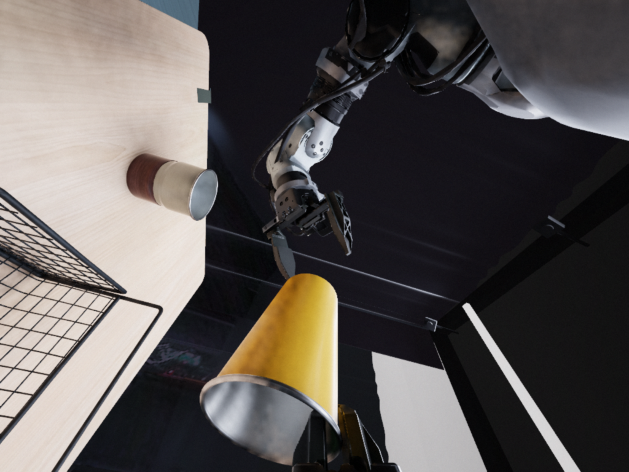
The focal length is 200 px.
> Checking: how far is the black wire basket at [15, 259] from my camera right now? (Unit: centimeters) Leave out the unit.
17.2
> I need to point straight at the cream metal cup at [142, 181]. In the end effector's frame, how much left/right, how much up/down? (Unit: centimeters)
22.9 to the left, then 20.0 up
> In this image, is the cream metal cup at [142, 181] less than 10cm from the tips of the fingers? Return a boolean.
false
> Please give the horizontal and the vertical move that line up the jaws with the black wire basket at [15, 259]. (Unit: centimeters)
26.6 to the left, then 10.0 up
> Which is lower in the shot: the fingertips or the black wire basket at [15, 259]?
the fingertips
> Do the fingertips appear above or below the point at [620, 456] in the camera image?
above
